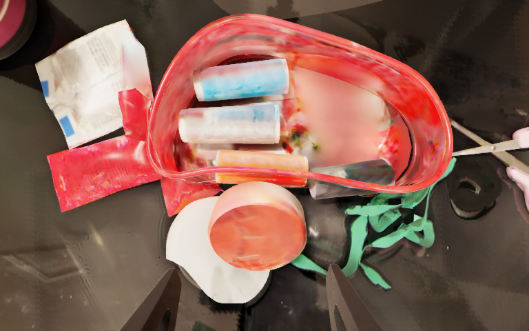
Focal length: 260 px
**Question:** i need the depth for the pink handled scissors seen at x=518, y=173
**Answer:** 6.5 inches

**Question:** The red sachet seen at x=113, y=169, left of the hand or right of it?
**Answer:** left

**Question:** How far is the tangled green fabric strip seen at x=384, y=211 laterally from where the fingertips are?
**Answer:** right: 3.1 inches

